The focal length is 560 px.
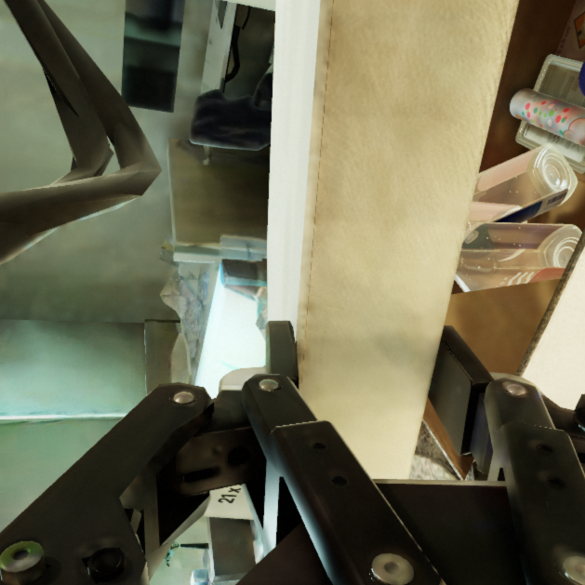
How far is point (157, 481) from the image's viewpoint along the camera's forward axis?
0.125m

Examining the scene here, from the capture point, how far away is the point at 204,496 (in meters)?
0.121

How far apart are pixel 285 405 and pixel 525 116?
23.39 inches

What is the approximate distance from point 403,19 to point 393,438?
0.116 m

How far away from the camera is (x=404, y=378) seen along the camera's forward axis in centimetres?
15.8

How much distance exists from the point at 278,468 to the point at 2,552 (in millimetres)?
43

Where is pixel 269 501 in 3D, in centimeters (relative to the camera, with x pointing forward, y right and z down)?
(10.5, -0.4, 3.9)

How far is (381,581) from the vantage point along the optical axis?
69 mm

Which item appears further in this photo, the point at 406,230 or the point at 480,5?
the point at 406,230

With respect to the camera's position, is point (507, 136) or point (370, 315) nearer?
point (370, 315)

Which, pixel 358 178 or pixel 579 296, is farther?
pixel 579 296

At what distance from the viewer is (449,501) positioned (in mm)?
94

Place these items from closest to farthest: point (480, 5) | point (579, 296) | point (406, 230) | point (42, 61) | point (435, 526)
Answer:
point (42, 61), point (435, 526), point (480, 5), point (406, 230), point (579, 296)

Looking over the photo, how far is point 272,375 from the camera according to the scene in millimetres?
126

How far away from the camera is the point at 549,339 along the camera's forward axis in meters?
0.288

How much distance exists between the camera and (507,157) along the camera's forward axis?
675 millimetres

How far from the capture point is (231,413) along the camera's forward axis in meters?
0.121

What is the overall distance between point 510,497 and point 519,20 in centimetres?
63.2

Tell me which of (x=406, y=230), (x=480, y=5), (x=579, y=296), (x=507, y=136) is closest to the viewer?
(x=480, y=5)

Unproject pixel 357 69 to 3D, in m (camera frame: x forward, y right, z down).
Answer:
(0.116, 0.014, -0.046)

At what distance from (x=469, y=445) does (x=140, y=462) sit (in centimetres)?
8.3

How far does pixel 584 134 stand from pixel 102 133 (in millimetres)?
561

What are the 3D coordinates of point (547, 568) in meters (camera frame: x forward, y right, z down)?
(0.073, 0.033, 0.036)
